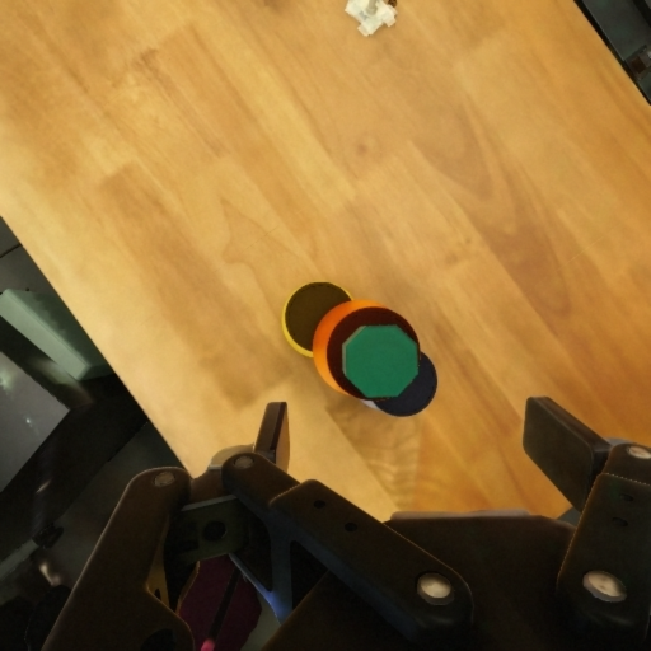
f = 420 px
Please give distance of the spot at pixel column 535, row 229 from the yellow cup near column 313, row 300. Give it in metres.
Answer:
0.252 m
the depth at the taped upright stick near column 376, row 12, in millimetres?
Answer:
427 mm
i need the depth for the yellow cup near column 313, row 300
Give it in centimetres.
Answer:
34.3 cm
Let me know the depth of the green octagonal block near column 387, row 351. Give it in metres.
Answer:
0.221 m
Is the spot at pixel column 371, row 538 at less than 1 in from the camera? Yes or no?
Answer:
no
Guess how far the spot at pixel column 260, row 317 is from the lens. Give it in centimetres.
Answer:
42.6 cm
